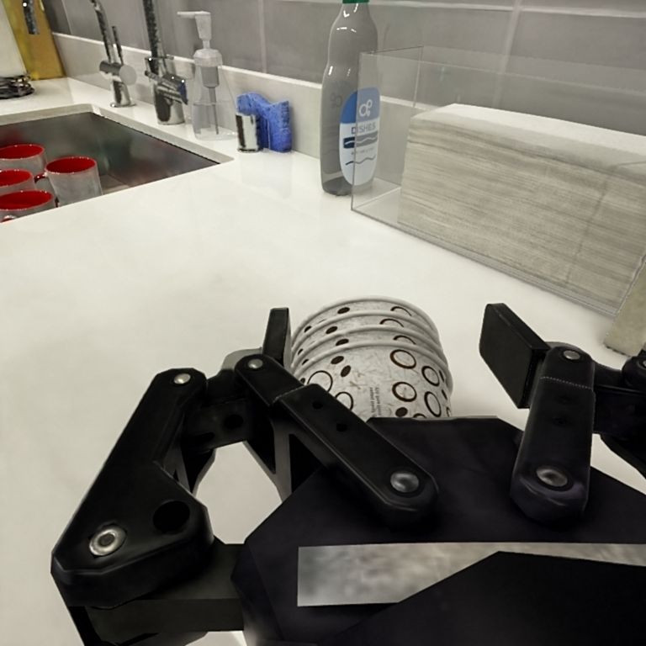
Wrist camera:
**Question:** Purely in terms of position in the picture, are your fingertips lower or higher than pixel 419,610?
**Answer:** higher

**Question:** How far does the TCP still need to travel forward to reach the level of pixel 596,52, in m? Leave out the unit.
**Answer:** 0.31

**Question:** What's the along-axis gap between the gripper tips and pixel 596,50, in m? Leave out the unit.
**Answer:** 0.31

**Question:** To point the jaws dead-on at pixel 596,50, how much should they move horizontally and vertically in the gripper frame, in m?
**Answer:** right: 0.24, up: 0.13

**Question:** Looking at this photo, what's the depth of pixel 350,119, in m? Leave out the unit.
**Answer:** 0.52

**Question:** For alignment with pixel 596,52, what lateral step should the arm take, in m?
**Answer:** right: 0.24

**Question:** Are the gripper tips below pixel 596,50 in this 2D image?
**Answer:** yes

